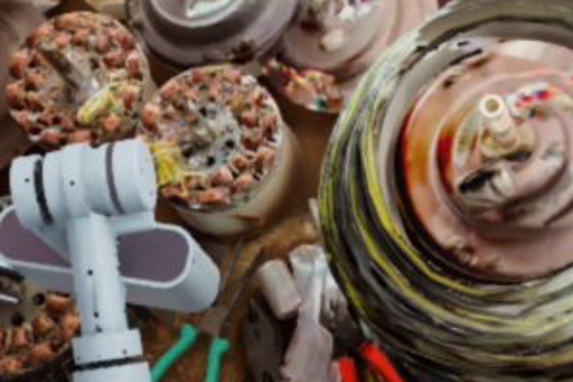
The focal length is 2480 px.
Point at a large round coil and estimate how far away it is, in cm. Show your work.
Location: (523, 118)
Edges: (517, 40), (517, 281)
Span in pixels = 281 - 40 = 241 px
True span: about 18.6 cm
Depth = focal length * true span / span in pixels = 2480 * 18.6 / 241 = 191.4 cm
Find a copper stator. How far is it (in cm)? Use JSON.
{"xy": [205, 143], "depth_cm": 198.6}
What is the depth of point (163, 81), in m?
2.124
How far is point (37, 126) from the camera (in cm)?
202.8
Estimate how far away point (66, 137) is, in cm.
202.1
